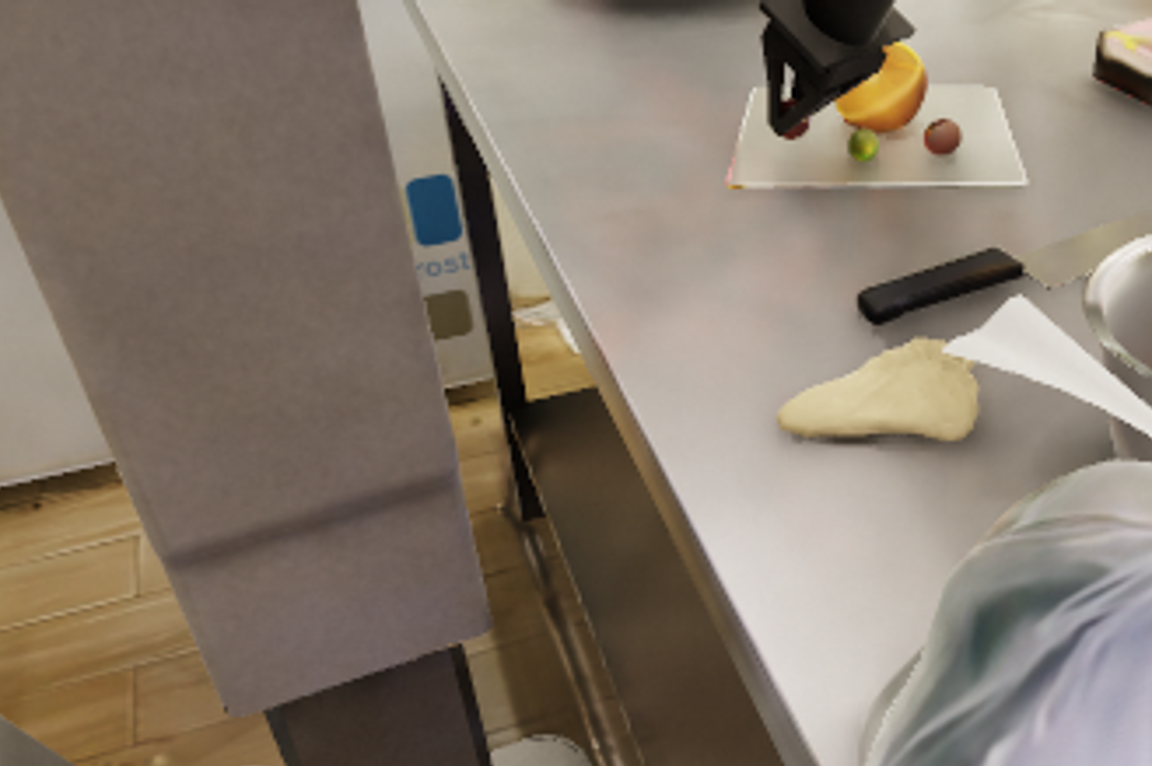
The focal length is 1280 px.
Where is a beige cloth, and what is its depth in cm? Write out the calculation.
Location: (950, 400)
Endpoints: (816, 386), (980, 390)
Apparent size = √((980 − 816)² + (390 − 386)²) = 164 px
True size ≈ 9.1 cm
Depth = focal length × true size / apparent size = 1280 × 9.1 / 164 = 71.0 cm
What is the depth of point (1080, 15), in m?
1.211
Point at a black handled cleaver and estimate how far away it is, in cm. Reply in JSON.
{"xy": [1094, 246], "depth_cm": 84.8}
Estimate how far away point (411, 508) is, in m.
0.679
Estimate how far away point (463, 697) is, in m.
0.805
